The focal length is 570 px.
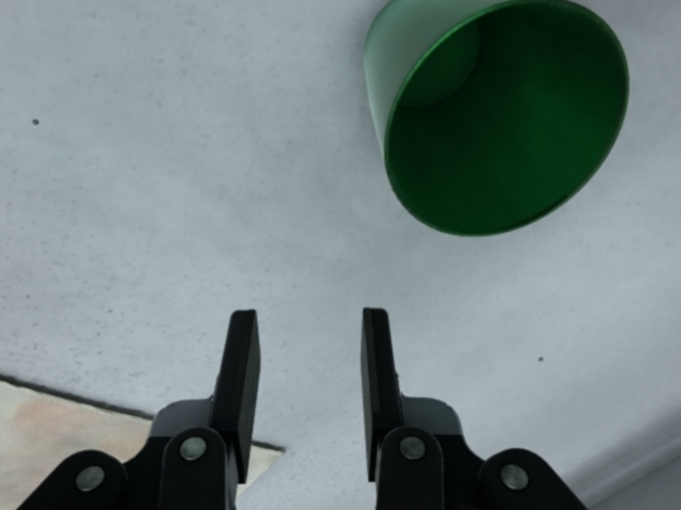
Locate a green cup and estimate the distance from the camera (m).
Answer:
(440, 93), 0.250 m

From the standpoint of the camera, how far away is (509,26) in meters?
0.21

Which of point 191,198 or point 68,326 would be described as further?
point 68,326

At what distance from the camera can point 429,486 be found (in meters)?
0.10

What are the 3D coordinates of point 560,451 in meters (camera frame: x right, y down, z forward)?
(0.175, 0.156, 0.462)

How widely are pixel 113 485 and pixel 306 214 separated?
0.19 m

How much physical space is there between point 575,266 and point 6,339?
313 millimetres

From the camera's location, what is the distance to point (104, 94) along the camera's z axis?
0.22 meters

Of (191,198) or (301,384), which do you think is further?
(301,384)

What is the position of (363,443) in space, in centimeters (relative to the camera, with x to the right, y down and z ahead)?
(1.6, 13.1, 40.1)

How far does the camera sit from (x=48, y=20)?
8.02 inches

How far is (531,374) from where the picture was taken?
1.288 ft

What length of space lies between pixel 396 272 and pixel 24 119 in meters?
0.19

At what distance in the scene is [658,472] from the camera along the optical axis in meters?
0.48

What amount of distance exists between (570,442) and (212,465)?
0.42m

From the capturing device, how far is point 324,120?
250 millimetres

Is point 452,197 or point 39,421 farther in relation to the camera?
point 39,421

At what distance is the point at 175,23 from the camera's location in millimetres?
213
